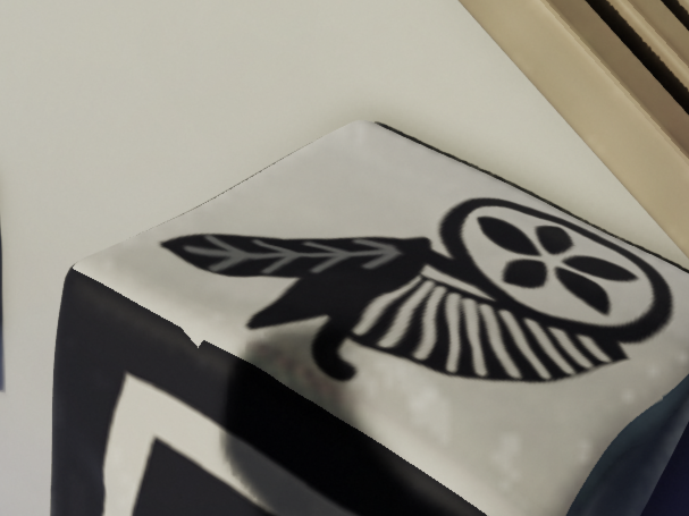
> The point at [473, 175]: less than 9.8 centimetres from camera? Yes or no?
no
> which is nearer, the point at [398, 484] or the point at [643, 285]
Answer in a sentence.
Between the point at [643, 285] and the point at [398, 484], the nearer to the camera turns out to be the point at [398, 484].
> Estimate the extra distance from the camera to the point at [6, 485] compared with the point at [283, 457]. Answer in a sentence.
Relative to the camera, the point at [6, 485] is deeper than the point at [283, 457] by 20.4 centimetres.
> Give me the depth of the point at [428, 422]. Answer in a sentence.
In this image, the depth of the point at [428, 422] is roughly 13.5 centimetres.
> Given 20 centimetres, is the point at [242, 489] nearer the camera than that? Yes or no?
yes
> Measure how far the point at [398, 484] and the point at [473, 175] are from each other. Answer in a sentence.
Taking depth into account, the point at [398, 484] and the point at [473, 175] are 7.8 centimetres apart.
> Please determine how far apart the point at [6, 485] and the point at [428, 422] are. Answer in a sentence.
The point at [428, 422] lies at a distance from the point at [6, 485] of about 24.7 centimetres.
